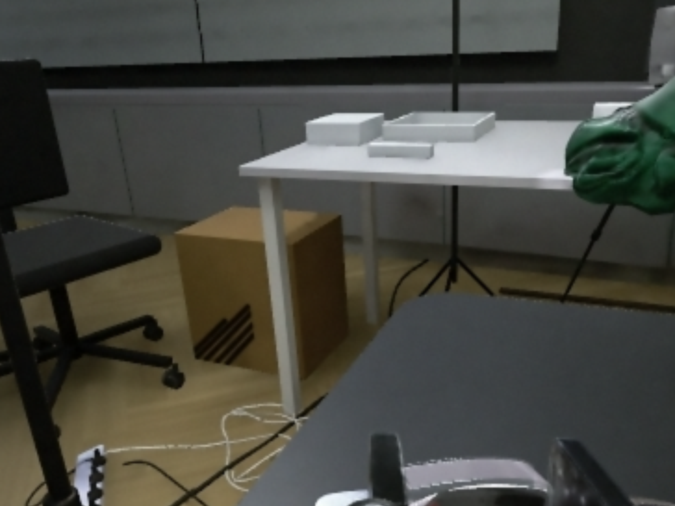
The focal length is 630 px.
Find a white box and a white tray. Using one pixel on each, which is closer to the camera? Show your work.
White box: pixel (360, 128), depth ≈ 169.7 cm
White tray: pixel (458, 121), depth ≈ 192.7 cm
Comparison: 169.7 < 192.7
Answer: white box
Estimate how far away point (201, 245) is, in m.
1.971
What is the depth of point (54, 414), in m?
1.883
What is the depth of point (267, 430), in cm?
175.1
